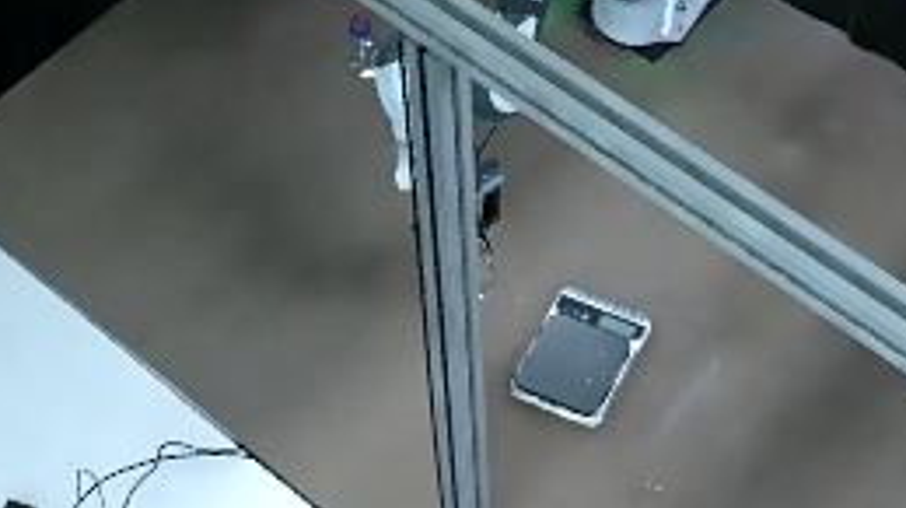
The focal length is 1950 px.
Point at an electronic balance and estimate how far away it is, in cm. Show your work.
Pixel: (589, 338)
Edges: (536, 332), (622, 378)
Size in the image = √((622 - 536)² + (378 - 332)²) = 98 px
Actual size ≈ 14.6 cm
Distance from the camera = focal length × actual size / size in the image = 1950 × 14.6 / 98 = 290.5 cm
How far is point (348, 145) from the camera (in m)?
3.099
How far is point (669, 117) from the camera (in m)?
3.093
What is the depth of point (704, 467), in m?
2.803
